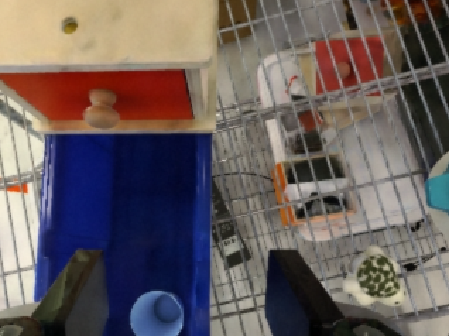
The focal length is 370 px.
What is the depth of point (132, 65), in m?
0.193
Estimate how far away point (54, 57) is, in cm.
19.5
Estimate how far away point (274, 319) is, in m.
0.099
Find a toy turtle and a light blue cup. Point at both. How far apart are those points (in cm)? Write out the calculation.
Toy turtle: at (370, 274), depth ≈ 36.9 cm
Light blue cup: at (160, 312), depth ≈ 40.5 cm
Offset in the image plane ≈ 21.9 cm
Depth offset = 40.5 - 36.9 = 3.6 cm
Straight-line distance = √(offset in the image plane² + depth offset²) = √(21.9² + 3.6²) = 22.2 cm
